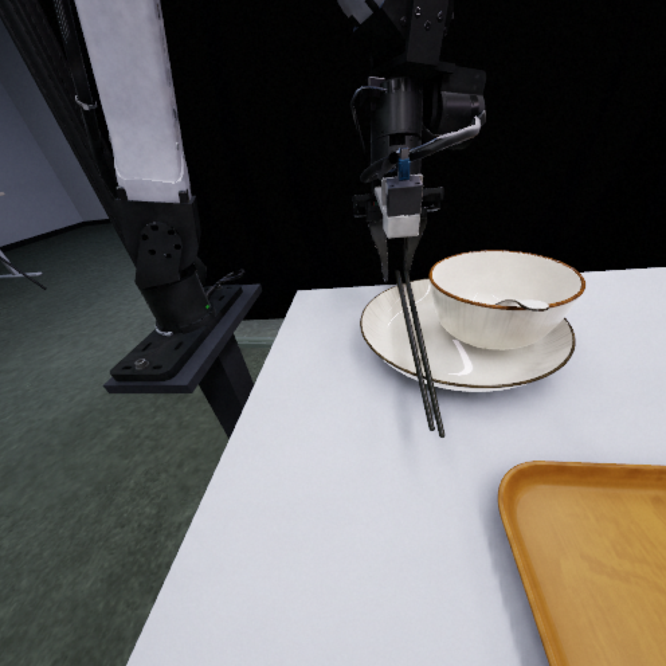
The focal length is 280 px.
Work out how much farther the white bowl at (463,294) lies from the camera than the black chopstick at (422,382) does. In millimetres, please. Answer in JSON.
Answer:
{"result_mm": 102}
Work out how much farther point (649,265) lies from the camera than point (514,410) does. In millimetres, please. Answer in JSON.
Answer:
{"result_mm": 962}
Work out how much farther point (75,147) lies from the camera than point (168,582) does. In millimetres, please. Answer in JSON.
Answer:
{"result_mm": 852}
